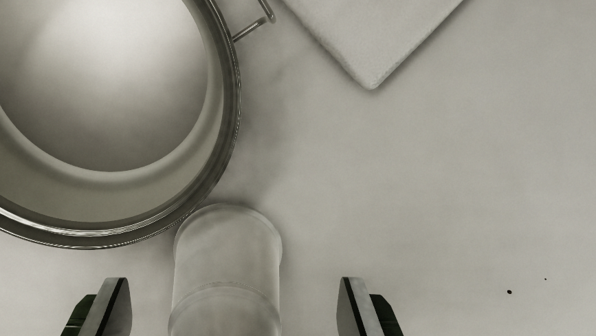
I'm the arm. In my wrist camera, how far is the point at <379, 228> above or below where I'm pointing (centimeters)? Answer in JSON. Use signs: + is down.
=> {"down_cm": -0.3}
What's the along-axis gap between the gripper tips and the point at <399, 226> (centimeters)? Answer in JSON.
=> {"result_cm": 3.3}
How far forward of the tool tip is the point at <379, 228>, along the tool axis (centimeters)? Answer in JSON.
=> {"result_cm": 3.3}
